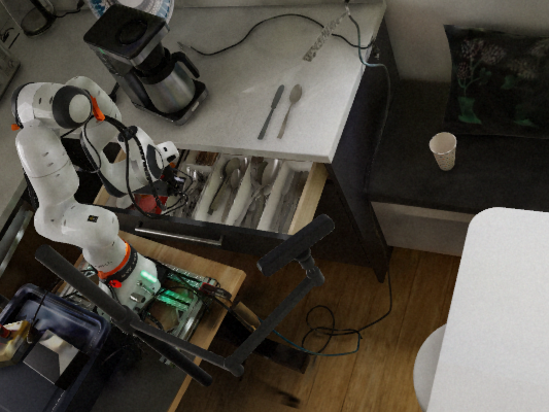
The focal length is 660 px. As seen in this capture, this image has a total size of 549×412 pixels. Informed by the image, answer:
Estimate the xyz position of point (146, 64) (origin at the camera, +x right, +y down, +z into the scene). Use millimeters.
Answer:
(-396, -439, 2034)

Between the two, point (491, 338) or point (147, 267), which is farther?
point (147, 267)

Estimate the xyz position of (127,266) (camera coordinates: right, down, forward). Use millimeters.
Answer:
(-421, 172, 1873)

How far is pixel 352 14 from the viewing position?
7.280ft

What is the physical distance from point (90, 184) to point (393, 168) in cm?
123.0

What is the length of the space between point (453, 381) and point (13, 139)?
179.2cm

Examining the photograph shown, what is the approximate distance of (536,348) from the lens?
162.8 centimetres

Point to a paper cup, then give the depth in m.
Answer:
(445, 145), 2.200 m

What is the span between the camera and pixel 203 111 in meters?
2.210

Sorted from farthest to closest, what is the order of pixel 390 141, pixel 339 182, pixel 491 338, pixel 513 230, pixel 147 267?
pixel 390 141 → pixel 339 182 → pixel 147 267 → pixel 513 230 → pixel 491 338

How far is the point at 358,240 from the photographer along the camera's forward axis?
2.404 m

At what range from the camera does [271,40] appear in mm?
2286

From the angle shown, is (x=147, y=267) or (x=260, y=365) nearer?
(x=147, y=267)

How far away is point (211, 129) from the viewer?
7.063 ft

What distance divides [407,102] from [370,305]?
0.813 meters

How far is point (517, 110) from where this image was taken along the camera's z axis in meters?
2.094

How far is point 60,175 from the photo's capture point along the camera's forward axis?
63.39 inches

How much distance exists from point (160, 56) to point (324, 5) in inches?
24.73

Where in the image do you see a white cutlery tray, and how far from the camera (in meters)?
(234, 214), 2.108 meters
